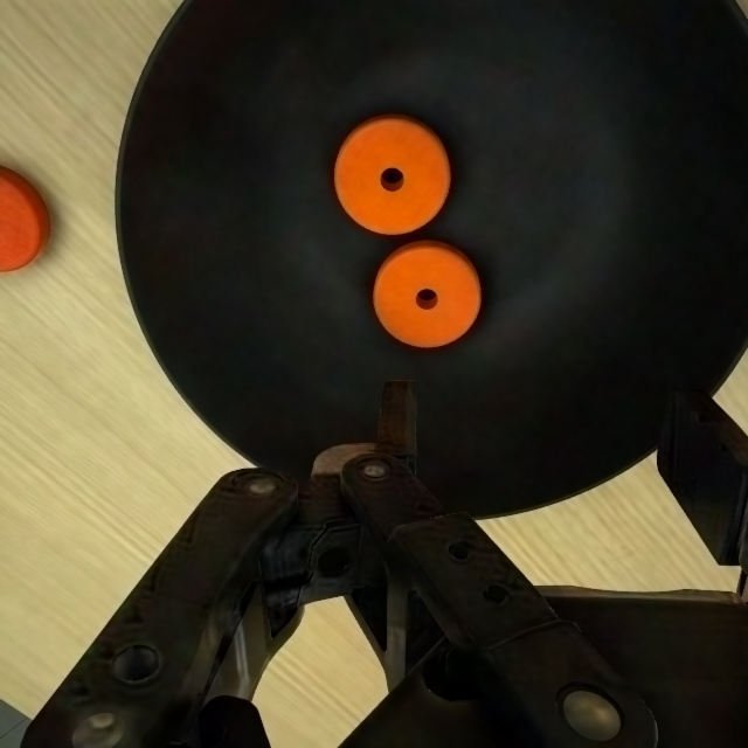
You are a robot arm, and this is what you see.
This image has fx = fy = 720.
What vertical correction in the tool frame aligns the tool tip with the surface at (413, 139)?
5.4 centimetres up
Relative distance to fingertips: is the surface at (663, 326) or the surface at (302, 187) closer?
the surface at (663, 326)
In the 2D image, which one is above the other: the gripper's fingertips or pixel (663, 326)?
pixel (663, 326)
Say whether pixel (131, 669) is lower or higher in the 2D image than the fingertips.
lower
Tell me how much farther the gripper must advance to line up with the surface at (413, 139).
8.0 centimetres
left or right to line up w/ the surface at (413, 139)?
left
